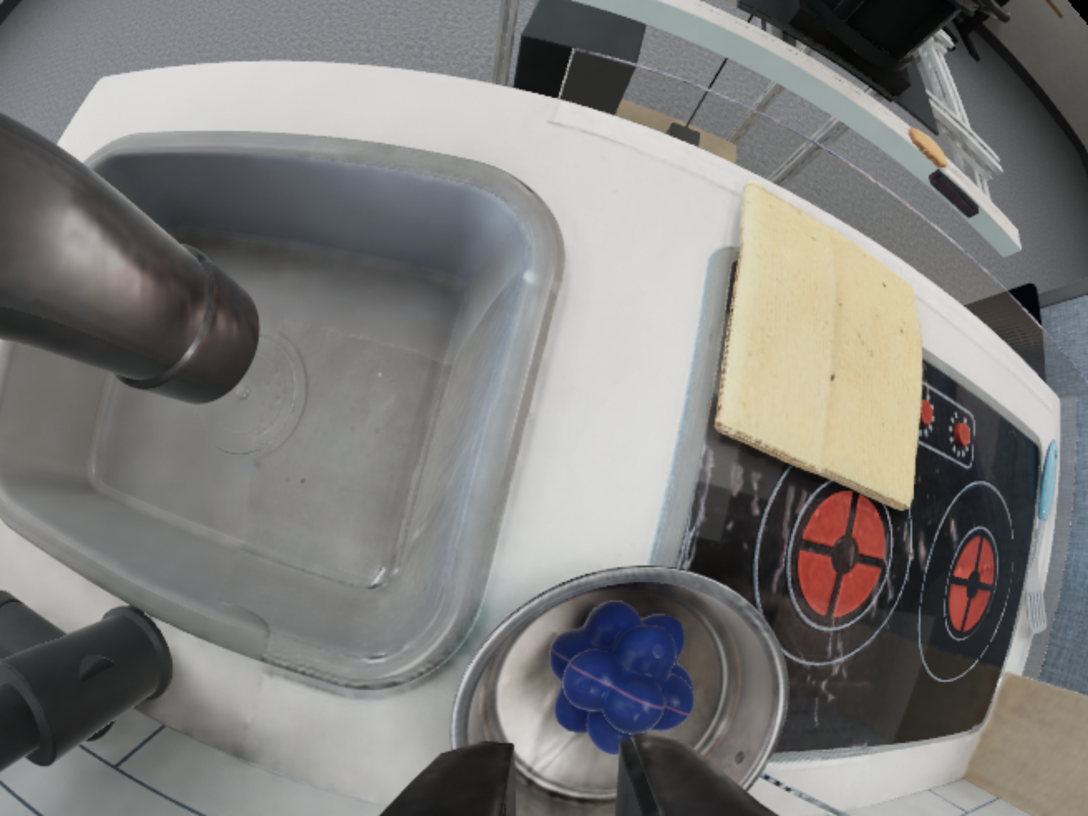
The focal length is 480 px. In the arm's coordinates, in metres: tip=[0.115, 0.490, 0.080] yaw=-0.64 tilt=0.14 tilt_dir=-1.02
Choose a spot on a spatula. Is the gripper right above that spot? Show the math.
Spatula: at (1032, 592)
Going straight down, the gripper lands at: (514, 646)
Gap right in the picture ≈ 0.331 m
Gap up in the picture ≈ -0.029 m (as if seen from straight overhead; perspective puts the point's pixel above the landing spot)
Picture right, in the arm's axes = (cos(yaw), sin(yaw)) = (cos(-0.64), sin(-0.64)) = (0.802, -0.597)
Picture up, in the arm's axes = (-sin(yaw), cos(yaw)) = (0.597, 0.802)
Move = gap right × picture right + gap up × picture up = 0.331 × (0.802, -0.597) + (-0.029) × (0.597, 0.802) = (0.248, -0.221) m
Target = tip + move = (0.115, 0.490) + (0.248, -0.221) = (0.363, 0.269) m
Distance to move = √(0.248² + (-0.221)²) = 0.332 m
Lined up (within 0.02 m)? 0.332 ≥ 0.02, so no
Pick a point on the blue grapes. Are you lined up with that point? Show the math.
Blue grapes: at (636, 684)
Going straight down, the gripper lands at: (514, 646)
Gap right in the picture ≈ 0.028 m
Gap up in the picture ≈ 0.000 m
Picture right, in the arm's axes = (cos(yaw), sin(yaw)) = (cos(-0.64), sin(-0.64)) = (0.802, -0.597)
Picture up, in the arm's axes = (-sin(yaw), cos(yaw)) = (0.597, 0.802)
Move = gap right × picture right + gap up × picture up = 0.028 × (0.802, -0.597) + 0.000 × (0.597, 0.802) = (0.022, -0.017) m
Target = tip + move = (0.115, 0.490) + (0.022, -0.017) = (0.137, 0.473) m
Distance to move = √(0.022² + (-0.017)²) = 0.028 m
Lined up (within 0.02 m)? 0.028 ≥ 0.02, so no
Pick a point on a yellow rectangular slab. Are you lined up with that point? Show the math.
Yellow rectangular slab: at (791, 402)
Going straight down, the gripper lands at: (514, 646)
Gap right in the picture ≈ 0.095 m
Gap up in the picture ≈ 0.078 m
Picture right, in the arm's axes = (cos(yaw), sin(yaw)) = (cos(-0.64), sin(-0.64)) = (0.802, -0.597)
Picture up, in the arm's axes = (-sin(yaw), cos(yaw)) = (0.597, 0.802)
Move = gap right × picture right + gap up × picture up = 0.095 × (0.802, -0.597) + 0.078 × (0.597, 0.802) = (0.123, 0.006) m
Target = tip + move = (0.115, 0.490) + (0.123, 0.006) = (0.238, 0.496) m
Distance to move = √(0.123² + 0.006²) = 0.123 m
Lined up (within 0.02 m)? 0.123 ≥ 0.02, so no
